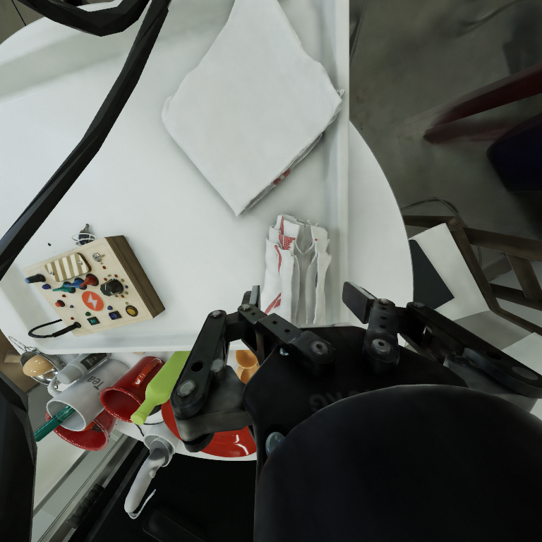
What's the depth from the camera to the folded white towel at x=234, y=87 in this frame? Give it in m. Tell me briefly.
Depth: 0.182 metres.

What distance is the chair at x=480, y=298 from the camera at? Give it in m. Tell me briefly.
That's 0.586 metres.

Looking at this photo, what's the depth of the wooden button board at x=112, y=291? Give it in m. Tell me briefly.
Maybe 0.261 metres.

